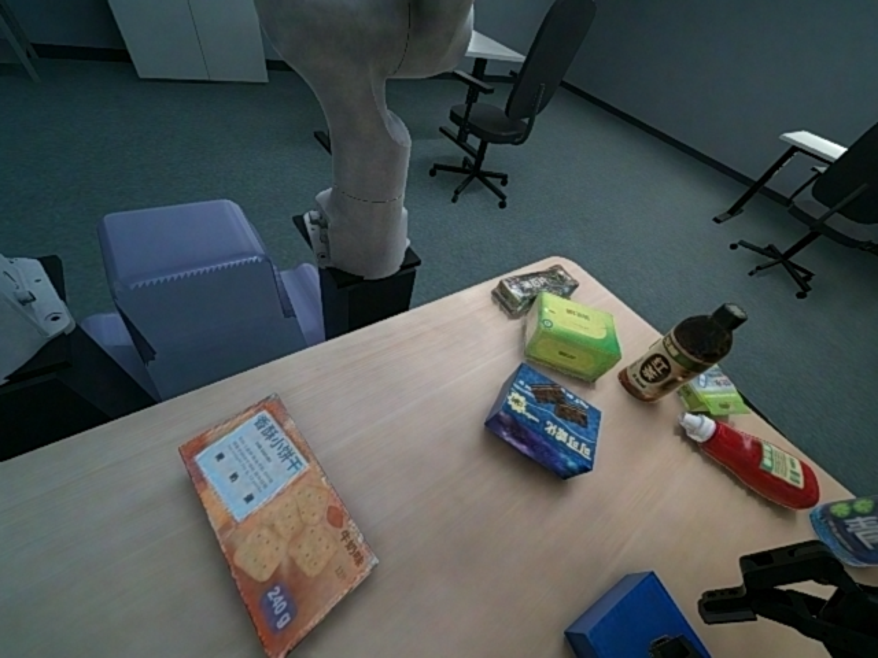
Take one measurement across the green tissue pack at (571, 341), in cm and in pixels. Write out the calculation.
True span: about 11.4 cm
Edges: (561, 371), (584, 305)
Apparent span = sqrt((584 - 561)^2 + (371 - 305)^2) = 70 px
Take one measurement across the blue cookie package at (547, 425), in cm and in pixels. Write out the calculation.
True span: about 10.2 cm
Edges: (528, 455), (570, 392)
Apparent span = sqrt((570 - 528)^2 + (455 - 392)^2) = 76 px
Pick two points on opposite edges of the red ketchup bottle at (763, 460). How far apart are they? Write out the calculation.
True span: about 7.3 cm
Edges: (749, 486), (773, 444)
Apparent span = sqrt((773 - 749)^2 + (486 - 444)^2) = 48 px
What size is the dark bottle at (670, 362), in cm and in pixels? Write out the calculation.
True span: about 16.4 cm
Edges: (629, 394), (721, 325)
Apparent span = sqrt((721 - 629)^2 + (394 - 325)^2) = 115 px
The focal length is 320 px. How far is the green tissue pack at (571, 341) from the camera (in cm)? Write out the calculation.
Depth = focal length * true span / apparent span = 320 * 11.4 / 70 = 52.1 cm
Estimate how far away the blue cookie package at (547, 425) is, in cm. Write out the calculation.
Depth = focal length * true span / apparent span = 320 * 10.2 / 76 = 42.9 cm
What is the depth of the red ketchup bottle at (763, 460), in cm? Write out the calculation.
Depth = focal length * true span / apparent span = 320 * 7.3 / 48 = 48.7 cm
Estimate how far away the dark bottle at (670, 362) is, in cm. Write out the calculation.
Depth = focal length * true span / apparent span = 320 * 16.4 / 115 = 45.6 cm
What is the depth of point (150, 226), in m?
0.505
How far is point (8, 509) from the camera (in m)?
0.295
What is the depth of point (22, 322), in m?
0.358
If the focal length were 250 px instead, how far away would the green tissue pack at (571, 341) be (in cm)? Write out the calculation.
Depth = focal length * true span / apparent span = 250 * 11.4 / 70 = 40.7 cm
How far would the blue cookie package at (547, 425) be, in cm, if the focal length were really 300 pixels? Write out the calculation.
Depth = focal length * true span / apparent span = 300 * 10.2 / 76 = 40.3 cm
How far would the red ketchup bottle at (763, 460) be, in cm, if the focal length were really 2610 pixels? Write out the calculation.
Depth = focal length * true span / apparent span = 2610 * 7.3 / 48 = 396.9 cm
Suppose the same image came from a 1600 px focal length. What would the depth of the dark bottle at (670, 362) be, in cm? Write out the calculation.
Depth = focal length * true span / apparent span = 1600 * 16.4 / 115 = 228.2 cm
